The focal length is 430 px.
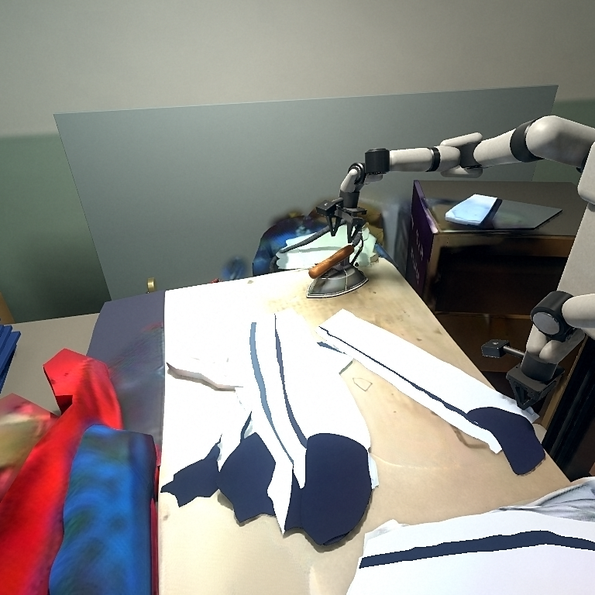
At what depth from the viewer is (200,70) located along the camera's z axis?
2.013 meters

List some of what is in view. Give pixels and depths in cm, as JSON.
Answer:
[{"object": "iron", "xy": [333, 274], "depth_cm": 128.1}]

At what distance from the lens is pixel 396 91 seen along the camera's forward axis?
224.3 centimetres

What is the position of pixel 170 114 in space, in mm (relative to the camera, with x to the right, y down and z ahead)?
(-442, -639, 1488)

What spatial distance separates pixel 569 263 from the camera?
97.4 centimetres

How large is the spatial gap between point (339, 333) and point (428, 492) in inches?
18.24

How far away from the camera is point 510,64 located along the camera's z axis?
7.503ft

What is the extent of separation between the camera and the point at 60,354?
904mm

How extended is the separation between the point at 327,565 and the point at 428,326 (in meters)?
0.665

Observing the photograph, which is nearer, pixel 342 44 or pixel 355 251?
pixel 355 251

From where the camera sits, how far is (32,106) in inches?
76.98

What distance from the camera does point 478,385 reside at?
95.1 cm

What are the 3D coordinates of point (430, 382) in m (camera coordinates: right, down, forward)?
(0.300, 0.191, 0.962)

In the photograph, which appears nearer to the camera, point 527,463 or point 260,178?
point 527,463

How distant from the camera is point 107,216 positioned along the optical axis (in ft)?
5.354

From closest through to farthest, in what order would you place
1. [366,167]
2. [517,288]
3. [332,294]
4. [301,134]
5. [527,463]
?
[527,463] → [366,167] → [332,294] → [517,288] → [301,134]

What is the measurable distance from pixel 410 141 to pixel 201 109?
2.693ft

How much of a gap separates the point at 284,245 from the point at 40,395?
0.907 meters
